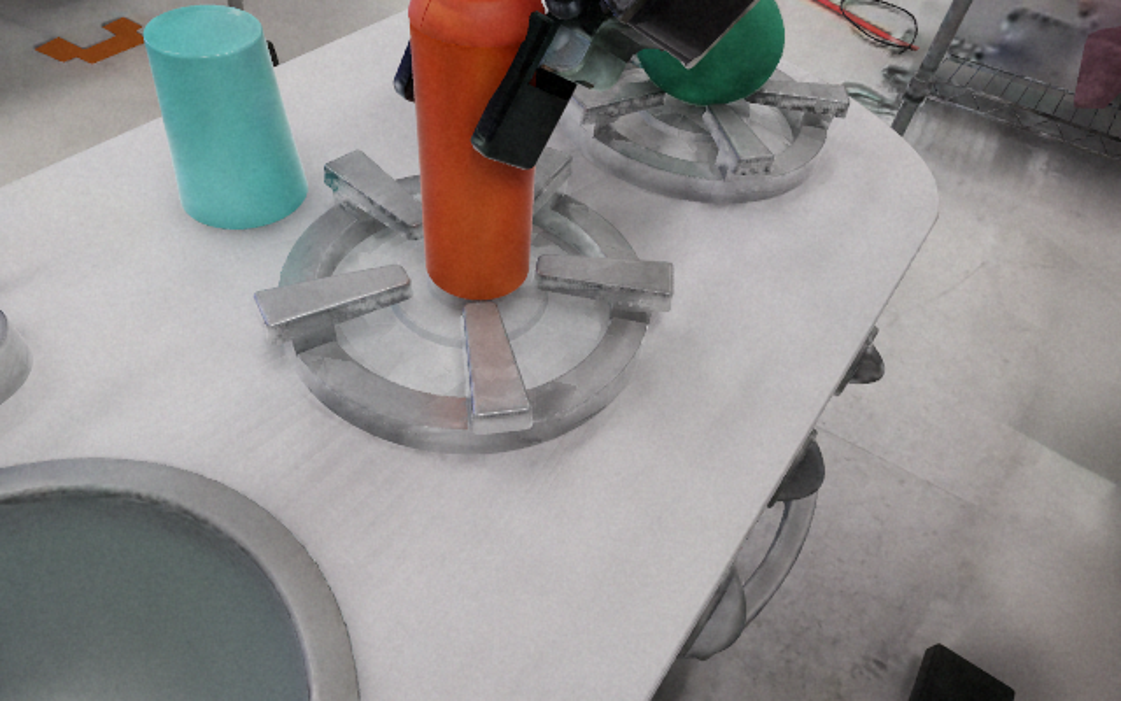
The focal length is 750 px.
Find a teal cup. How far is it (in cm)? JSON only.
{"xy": [221, 116], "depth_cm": 25.7}
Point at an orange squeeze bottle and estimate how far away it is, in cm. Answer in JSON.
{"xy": [480, 211], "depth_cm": 21.6}
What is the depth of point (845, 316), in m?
0.29
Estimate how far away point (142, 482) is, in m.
0.21
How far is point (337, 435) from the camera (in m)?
0.23
